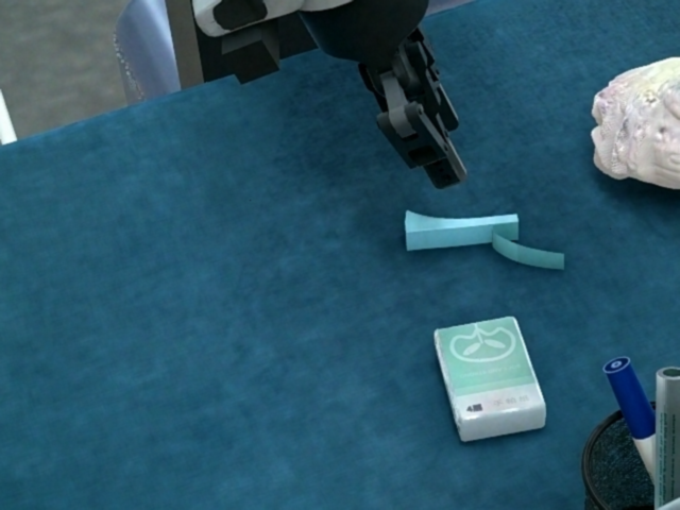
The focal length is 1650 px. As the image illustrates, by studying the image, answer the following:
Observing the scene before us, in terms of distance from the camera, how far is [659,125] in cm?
108.1

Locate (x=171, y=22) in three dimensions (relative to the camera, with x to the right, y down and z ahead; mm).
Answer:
(-155, -213, 1516)

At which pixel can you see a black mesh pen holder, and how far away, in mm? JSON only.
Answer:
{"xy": [592, 444], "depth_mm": 875}

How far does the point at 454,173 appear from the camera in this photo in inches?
40.68

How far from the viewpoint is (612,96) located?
3.648 ft

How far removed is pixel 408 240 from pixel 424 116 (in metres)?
0.153

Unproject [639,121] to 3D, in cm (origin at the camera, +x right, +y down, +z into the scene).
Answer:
(19.7, -8.8, 108.5)

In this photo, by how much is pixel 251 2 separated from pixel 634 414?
1.022 ft

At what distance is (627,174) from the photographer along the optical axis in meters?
1.100

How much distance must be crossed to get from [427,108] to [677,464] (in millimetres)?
271

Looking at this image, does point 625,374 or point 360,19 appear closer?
point 625,374

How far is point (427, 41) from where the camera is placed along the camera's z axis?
1032mm

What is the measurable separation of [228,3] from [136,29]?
95.0 centimetres

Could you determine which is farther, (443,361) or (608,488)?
(443,361)

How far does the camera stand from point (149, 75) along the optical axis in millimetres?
1821

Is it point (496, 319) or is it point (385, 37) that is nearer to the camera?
point (385, 37)

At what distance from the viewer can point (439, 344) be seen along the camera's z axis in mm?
1024

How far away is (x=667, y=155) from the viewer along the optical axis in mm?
1074
